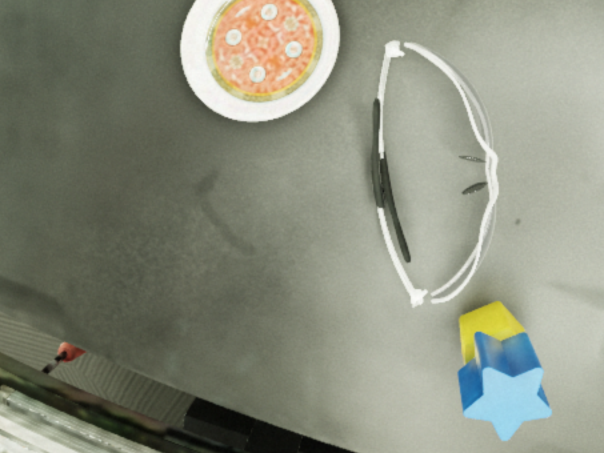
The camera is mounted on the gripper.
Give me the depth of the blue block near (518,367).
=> 22.4 centimetres
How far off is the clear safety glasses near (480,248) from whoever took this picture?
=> 24.5 centimetres
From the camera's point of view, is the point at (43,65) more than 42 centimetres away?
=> no
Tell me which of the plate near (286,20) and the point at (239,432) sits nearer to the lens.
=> the plate near (286,20)
